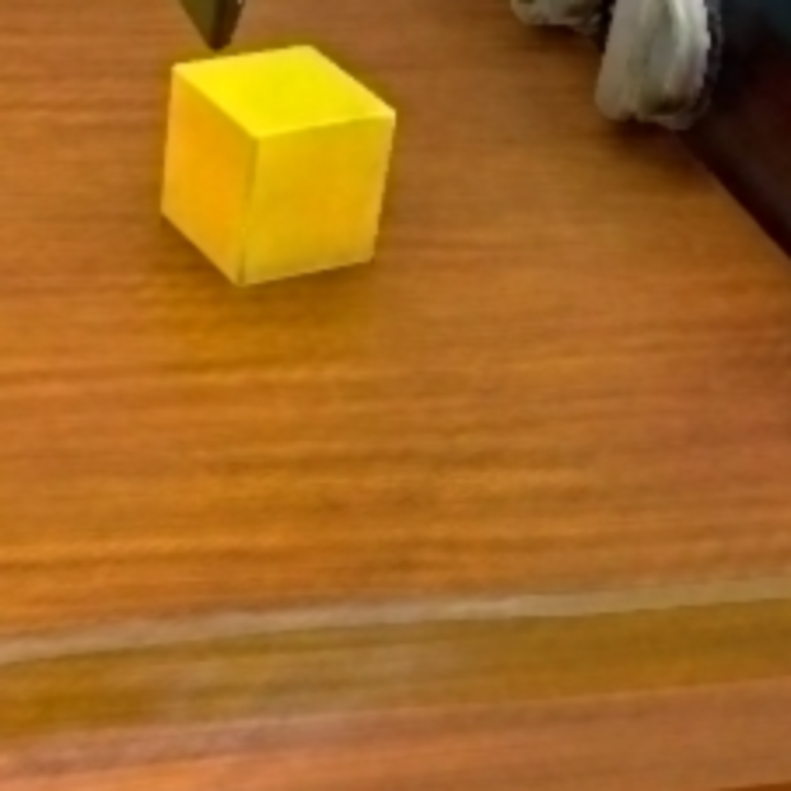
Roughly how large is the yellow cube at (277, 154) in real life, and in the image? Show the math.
Actual size ≈ 4.3 cm
Opposite edges: (267, 279), (287, 49)
Size in pixels = √((287 - 267)² + (279 - 49)²) = 231 px
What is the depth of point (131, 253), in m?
0.339
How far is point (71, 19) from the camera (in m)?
0.418
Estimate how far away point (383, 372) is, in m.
0.315
